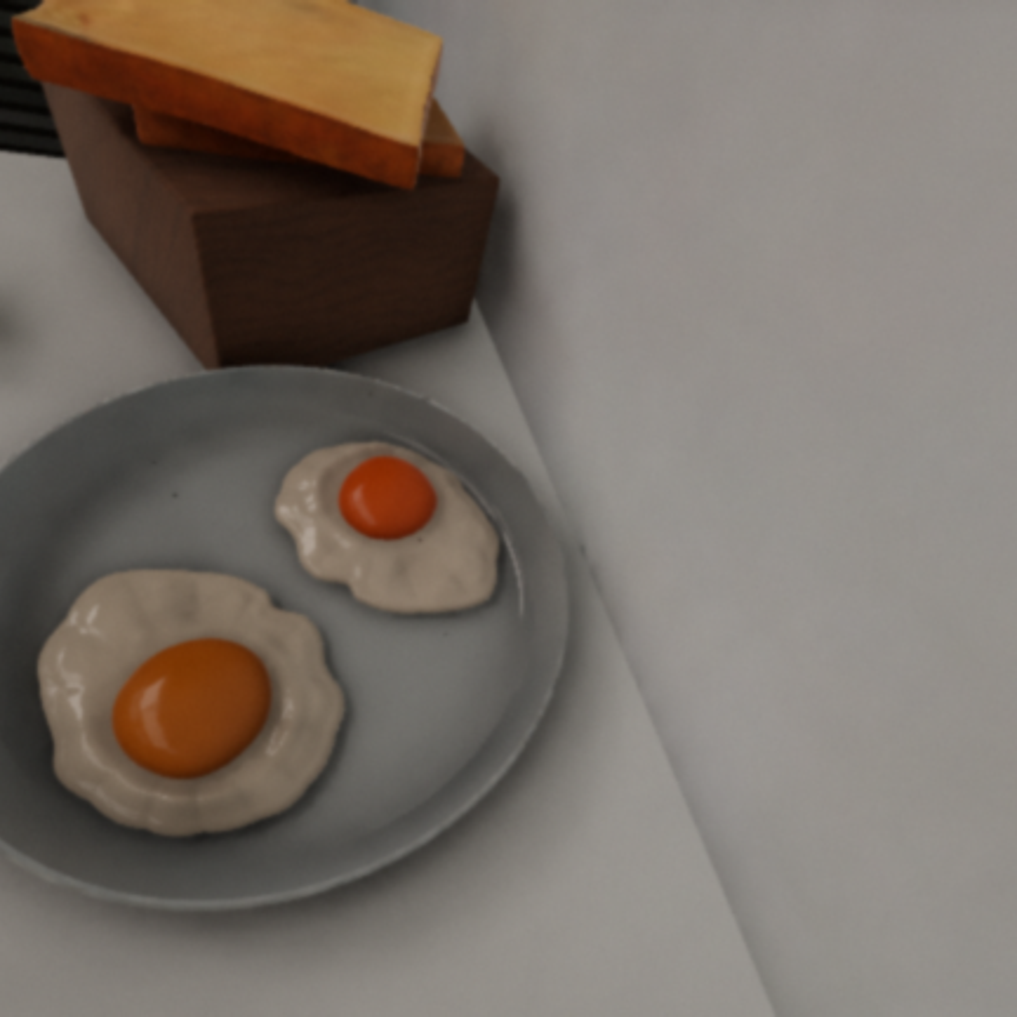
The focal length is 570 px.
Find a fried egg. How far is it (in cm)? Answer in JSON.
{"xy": [161, 700], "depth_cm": 15.1}
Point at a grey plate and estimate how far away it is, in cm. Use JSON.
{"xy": [406, 676], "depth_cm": 19.1}
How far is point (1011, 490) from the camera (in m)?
0.102
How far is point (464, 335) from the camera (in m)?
0.311
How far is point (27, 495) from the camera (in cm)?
17.8
